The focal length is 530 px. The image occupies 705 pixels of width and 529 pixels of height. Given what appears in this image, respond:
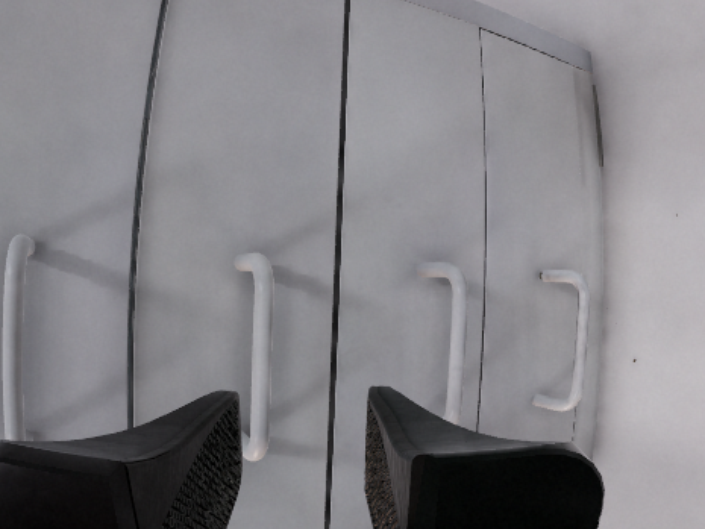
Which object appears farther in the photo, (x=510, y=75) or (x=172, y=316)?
(x=510, y=75)

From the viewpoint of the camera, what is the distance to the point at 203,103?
17.7cm

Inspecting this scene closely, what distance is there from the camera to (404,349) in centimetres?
21.7

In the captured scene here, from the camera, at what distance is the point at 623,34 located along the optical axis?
0.874 ft

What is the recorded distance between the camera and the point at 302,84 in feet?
0.641

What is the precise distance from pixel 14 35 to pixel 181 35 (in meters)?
0.063

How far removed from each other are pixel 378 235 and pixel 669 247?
0.164m

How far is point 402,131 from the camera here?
21.8 centimetres

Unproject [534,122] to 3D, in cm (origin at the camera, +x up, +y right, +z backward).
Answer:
(7.4, 9.7, -25.9)

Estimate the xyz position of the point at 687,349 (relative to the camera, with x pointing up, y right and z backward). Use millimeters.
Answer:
(-48, 174, -235)

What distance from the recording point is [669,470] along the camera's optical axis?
235 mm

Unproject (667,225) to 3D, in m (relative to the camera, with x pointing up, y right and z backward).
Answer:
(0.017, 0.170, -0.248)

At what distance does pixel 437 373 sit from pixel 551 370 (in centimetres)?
7.7

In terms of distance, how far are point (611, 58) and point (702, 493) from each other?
254 mm

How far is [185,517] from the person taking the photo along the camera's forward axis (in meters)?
0.079

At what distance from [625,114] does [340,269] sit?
199 millimetres

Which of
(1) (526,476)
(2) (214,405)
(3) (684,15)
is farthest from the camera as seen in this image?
(3) (684,15)

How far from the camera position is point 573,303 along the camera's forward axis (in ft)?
0.888

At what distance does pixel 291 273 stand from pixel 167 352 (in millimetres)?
54

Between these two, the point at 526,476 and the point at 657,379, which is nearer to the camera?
the point at 526,476

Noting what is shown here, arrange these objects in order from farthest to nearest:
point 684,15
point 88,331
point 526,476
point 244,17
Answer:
point 684,15, point 244,17, point 88,331, point 526,476

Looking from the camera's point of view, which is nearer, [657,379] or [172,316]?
[172,316]

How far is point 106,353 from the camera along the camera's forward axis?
161 mm
